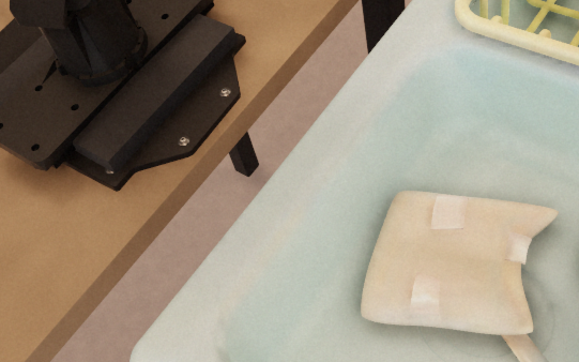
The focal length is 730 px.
Tell me the distance between point column 349, row 274 and point column 514, row 133. Report lengths in mm. Answer in a sentence.
Between point column 349, row 274 and point column 514, row 133, the distance is 117 millimetres.
Straight-line distance, point column 463, row 259 to point column 502, row 199 (mm)? Answer in a sentence.
The actual distance between point column 463, row 259 and point column 502, row 199 is close to 53 millimetres.
Relative to the camera, is point column 463, row 259 farther off than point column 6, row 193? True or false?
false
What's the camera depth reading for point column 514, row 133 (mm)? Answer in a sentence.
The range from the camera to point column 514, row 133 is 396 millimetres.
